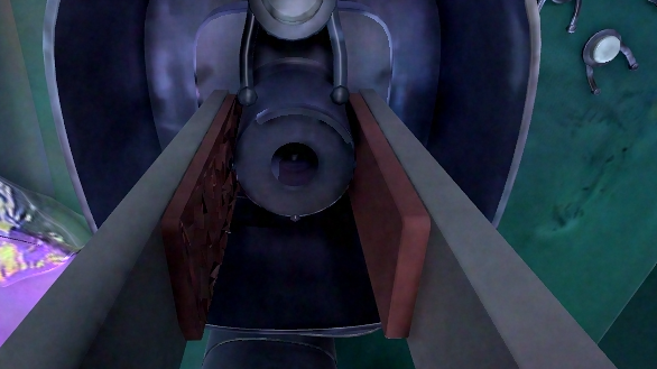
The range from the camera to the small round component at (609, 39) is 18 cm.
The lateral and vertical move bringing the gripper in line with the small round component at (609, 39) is 14 cm to the right and 1 cm up.
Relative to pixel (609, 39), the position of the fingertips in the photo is lower.
